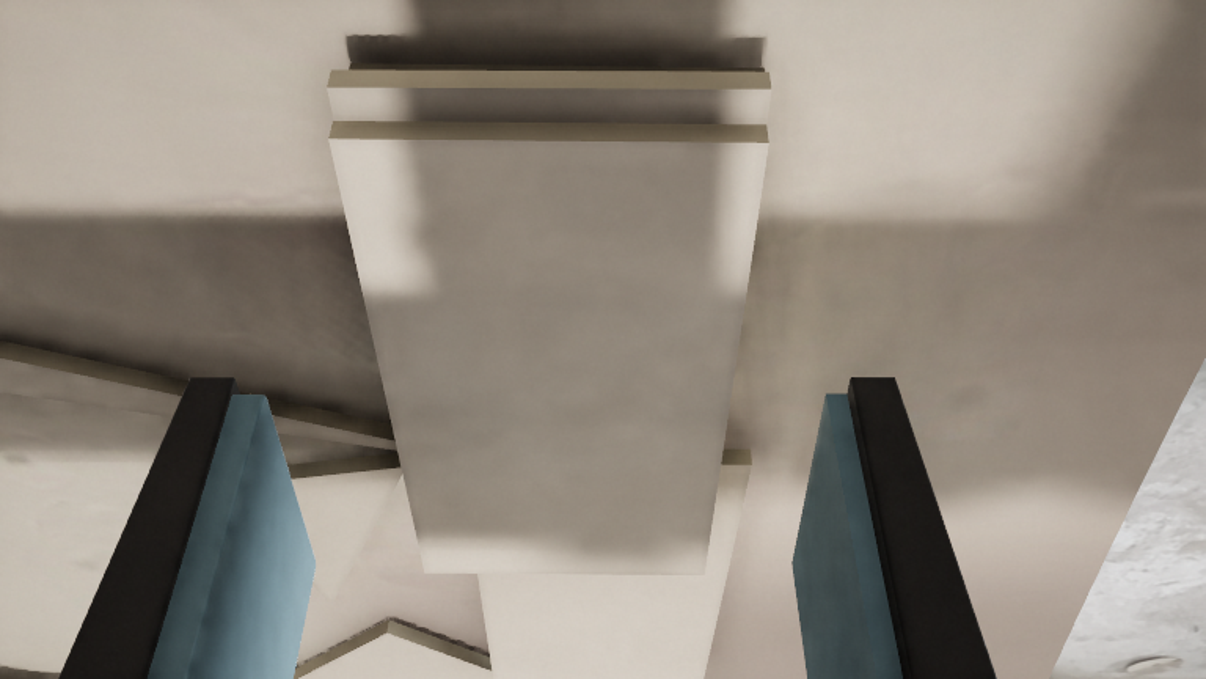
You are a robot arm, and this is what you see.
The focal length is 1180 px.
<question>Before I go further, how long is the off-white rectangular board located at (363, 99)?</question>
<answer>approximately 3.6 cm</answer>
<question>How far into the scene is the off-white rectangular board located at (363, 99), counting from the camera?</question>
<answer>approximately 9.6 cm</answer>
